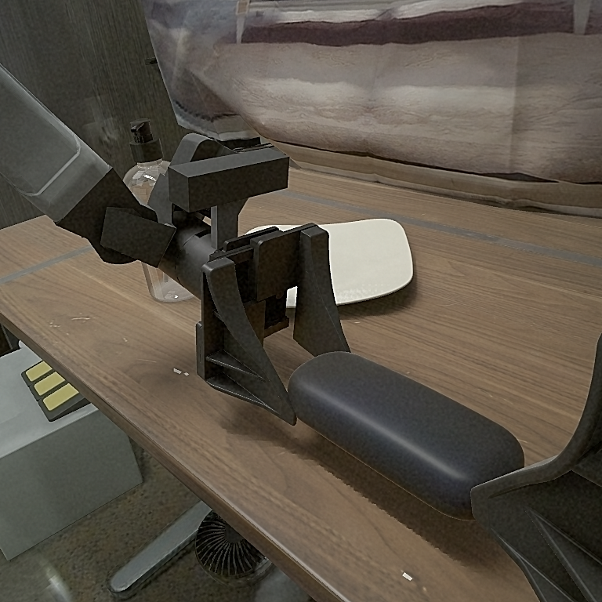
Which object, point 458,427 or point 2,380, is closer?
point 458,427

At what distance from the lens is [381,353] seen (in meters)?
0.50

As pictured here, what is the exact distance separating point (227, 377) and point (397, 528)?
0.16 meters

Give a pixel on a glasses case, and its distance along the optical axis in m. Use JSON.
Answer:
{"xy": [360, 396], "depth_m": 0.353}

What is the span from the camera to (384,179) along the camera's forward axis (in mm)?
900

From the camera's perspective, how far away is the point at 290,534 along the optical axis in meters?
0.34

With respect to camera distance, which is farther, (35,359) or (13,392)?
(35,359)

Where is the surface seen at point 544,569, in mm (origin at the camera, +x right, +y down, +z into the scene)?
(73, 81, 167)

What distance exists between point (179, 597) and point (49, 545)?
1.320ft

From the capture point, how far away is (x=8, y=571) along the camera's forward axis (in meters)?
1.35

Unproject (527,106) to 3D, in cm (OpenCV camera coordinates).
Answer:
(27.7, -23.7, 67.7)

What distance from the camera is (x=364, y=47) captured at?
84.8 cm

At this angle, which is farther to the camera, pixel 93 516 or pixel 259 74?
pixel 93 516

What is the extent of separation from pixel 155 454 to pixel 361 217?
0.47 metres

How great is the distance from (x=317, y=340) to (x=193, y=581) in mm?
1071

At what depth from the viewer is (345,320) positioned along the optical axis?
55.6 cm

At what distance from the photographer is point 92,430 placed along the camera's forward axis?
4.604 ft

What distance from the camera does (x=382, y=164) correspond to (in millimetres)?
871
